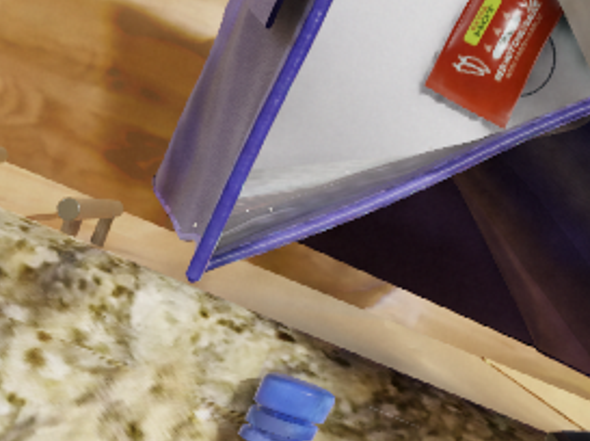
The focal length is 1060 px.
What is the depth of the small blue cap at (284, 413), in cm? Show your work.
Physical size ≈ 2.2 cm
Edge pixels: (255, 401), (317, 428)
Apparent size = √((317 − 255)² + (428 − 401)²) = 68 px
Distance from the camera = focal length × physical size / apparent size = 1060 × 2.2 / 68 = 34.3 cm
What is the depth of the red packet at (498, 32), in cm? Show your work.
Physical size ≈ 4.3 cm
Edge pixels: (461, 13), (539, 53)
Apparent size = √((539 − 461)² + (53 − 13)²) = 88 px
Distance from the camera = focal length × physical size / apparent size = 1060 × 4.3 / 88 = 51.8 cm
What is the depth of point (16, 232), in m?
0.367
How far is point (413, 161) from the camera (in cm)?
24.1
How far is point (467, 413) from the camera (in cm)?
35.8
